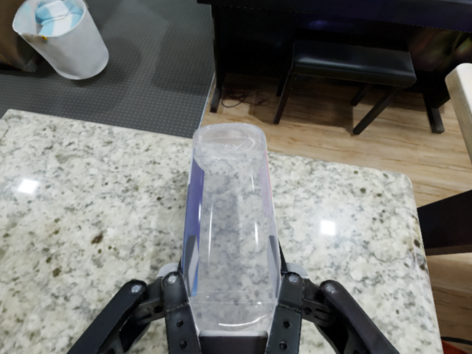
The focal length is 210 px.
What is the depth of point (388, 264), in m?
0.206
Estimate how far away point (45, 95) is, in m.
1.401
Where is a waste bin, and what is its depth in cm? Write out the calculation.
Location: (67, 45)
Edges: (42, 56), (88, 10)
Span in the image = √((88 − 42)² + (56 − 10)²) = 65 px
Physical span ≈ 37.6 cm
Depth = focal length × physical span / span in the image = 210 × 37.6 / 65 = 121.5 cm
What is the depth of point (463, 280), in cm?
98.7
